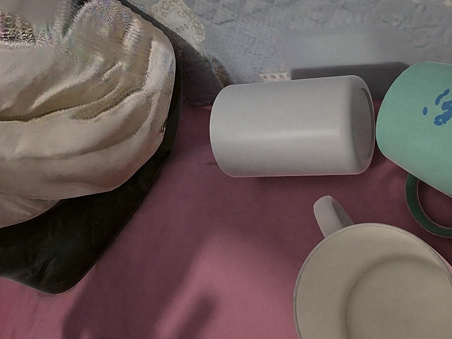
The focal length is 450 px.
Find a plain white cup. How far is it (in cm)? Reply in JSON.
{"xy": [343, 142], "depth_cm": 31.0}
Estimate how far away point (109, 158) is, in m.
0.438
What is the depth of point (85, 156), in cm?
43.7
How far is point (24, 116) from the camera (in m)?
0.415
